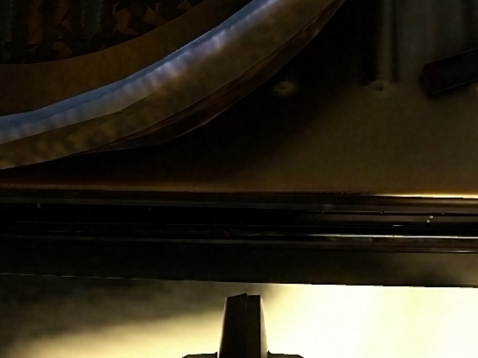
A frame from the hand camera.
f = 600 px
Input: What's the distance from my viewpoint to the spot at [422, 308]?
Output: Around 39.5 cm.
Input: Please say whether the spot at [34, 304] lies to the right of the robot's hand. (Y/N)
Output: N.
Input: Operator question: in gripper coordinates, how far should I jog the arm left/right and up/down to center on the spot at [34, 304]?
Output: 15.3 cm left, 11.7 cm down.
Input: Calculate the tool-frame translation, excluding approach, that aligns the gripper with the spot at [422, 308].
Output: 11.3 cm right, 10.4 cm down.
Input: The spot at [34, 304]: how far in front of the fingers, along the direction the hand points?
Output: Around 22.2 cm.
